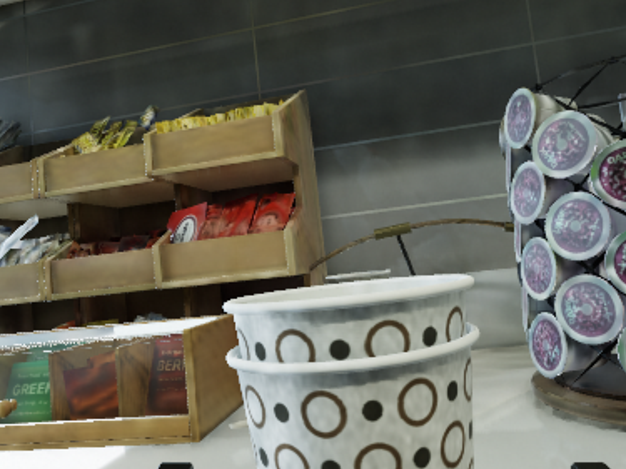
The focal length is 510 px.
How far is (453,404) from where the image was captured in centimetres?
15.3

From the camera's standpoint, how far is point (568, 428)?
373 mm

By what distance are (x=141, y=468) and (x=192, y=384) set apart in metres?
0.073

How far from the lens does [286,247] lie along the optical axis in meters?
0.545

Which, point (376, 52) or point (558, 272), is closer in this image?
point (558, 272)

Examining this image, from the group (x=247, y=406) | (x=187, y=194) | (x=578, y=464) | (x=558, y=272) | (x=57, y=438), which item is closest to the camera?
(x=578, y=464)

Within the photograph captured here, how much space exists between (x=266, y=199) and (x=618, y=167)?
36.6 centimetres

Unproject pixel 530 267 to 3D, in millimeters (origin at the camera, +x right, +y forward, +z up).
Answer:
(183, 421, -28)

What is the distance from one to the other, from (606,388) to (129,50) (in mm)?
803

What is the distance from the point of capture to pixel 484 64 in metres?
0.702

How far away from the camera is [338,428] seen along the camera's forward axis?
144mm

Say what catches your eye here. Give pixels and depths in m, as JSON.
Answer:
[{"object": "wooden tea box", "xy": [4, 398], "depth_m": 0.478}]

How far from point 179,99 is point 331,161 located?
268 millimetres

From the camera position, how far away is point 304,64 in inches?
29.94

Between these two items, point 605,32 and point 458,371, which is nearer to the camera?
point 458,371

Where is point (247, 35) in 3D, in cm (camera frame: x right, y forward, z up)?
(-10.1, 78.2, 31.0)

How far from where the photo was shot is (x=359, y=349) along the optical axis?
0.472 ft

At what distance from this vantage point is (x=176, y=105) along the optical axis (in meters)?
0.805
